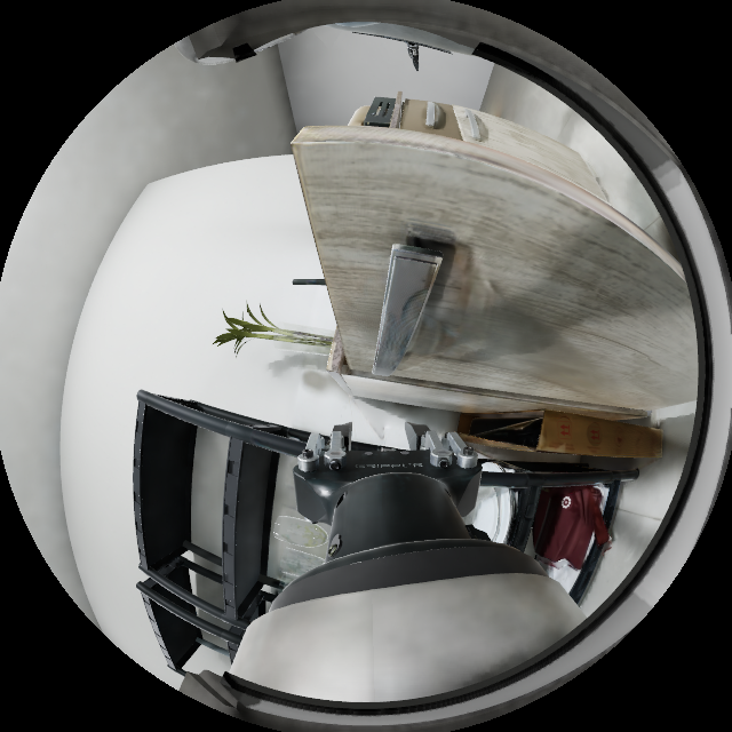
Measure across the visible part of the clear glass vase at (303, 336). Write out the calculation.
Physical span ≈ 7.3 cm
Endpoints: (302, 352), (305, 324)
Span in the image = √((305 − 302)² + (352 − 324)²) = 28 px
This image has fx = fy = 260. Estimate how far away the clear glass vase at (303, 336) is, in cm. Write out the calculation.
Depth = focal length × physical span / span in the image = 260 × 7.3 / 28 = 67.8 cm
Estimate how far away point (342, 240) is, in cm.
11.6
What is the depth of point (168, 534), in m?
0.574
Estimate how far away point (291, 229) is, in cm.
89.8
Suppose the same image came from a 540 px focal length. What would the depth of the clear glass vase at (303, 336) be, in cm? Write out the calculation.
Depth = focal length × physical span / span in the image = 540 × 7.3 / 28 = 140.8 cm
